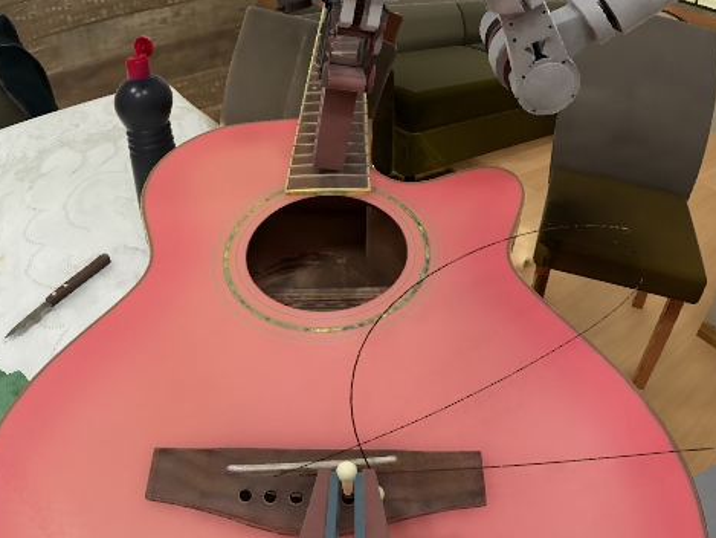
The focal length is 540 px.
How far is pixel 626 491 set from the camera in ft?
0.713

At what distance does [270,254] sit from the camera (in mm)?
468

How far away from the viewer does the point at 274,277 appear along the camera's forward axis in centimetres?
45.2

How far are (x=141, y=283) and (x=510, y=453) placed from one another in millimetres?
233

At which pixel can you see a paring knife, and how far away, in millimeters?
(63, 289), 575 millimeters

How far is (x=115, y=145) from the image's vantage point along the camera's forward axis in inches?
38.12

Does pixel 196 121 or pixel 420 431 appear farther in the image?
pixel 196 121

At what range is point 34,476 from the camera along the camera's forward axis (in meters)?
0.226

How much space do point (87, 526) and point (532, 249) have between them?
2.010 metres

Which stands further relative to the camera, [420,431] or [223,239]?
[223,239]

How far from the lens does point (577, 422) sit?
0.244 meters

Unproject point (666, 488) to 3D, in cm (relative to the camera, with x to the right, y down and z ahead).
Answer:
(15.1, 10.6, 21.7)

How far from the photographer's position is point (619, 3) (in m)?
0.411

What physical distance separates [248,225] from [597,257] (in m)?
1.051

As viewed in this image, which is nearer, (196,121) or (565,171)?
(196,121)

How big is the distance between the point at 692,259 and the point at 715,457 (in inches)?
22.77

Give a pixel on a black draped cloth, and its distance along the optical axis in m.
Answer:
[22,69], 1.250 m

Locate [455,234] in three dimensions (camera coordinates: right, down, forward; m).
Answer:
(0.062, -0.022, 0.336)

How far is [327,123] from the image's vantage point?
0.344m
